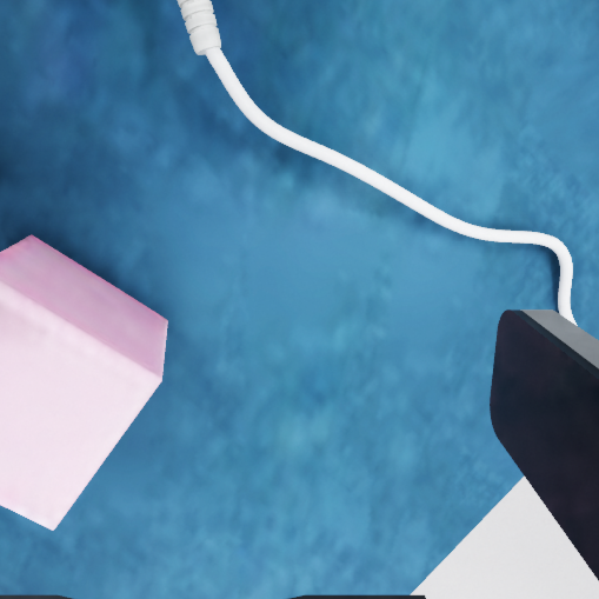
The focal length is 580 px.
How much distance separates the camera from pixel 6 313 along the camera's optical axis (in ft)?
0.595

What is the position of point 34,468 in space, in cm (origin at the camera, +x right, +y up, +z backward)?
(-9.1, -5.8, -19.7)

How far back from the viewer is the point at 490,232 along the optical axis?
10.16 inches

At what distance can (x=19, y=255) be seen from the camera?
0.685 ft

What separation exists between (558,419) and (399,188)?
169 mm

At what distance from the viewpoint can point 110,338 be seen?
0.198 meters

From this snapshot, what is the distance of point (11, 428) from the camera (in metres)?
0.192

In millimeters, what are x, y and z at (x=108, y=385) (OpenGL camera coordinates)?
(-65, -29, -194)

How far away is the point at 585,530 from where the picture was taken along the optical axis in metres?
0.071

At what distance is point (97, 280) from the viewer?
0.799ft

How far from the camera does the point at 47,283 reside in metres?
0.204

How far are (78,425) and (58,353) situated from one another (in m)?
0.027

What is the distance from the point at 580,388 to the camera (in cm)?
7.1

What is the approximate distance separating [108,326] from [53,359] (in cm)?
2.5

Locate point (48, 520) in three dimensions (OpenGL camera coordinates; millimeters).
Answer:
(-89, -78, -203)
